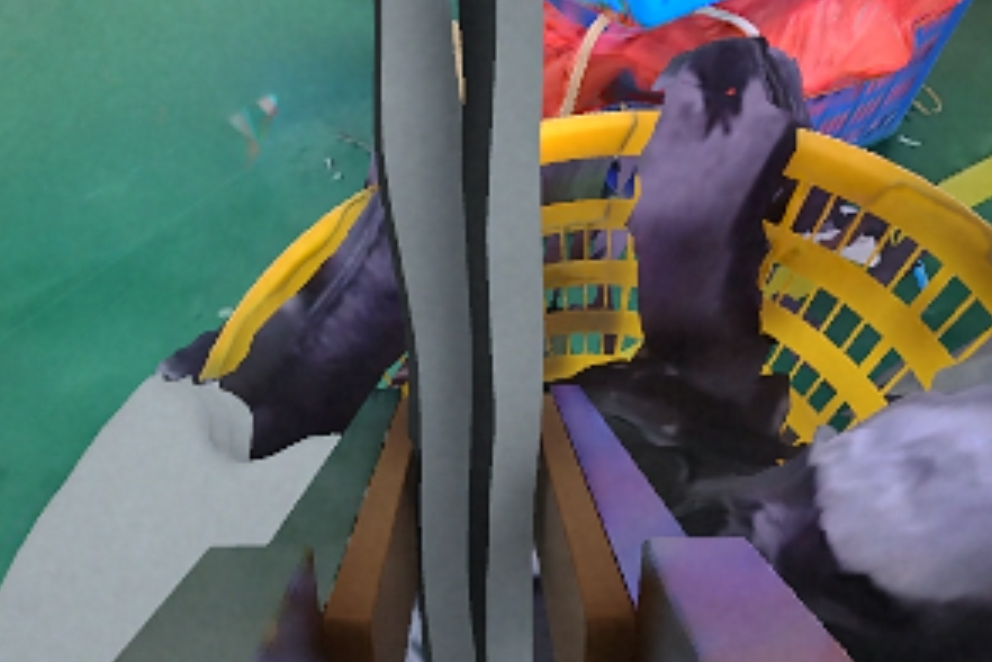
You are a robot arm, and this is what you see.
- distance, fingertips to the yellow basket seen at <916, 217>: 40.5 centimeters
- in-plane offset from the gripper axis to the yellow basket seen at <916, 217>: 25.9 centimeters to the right, then 1.7 centimeters up
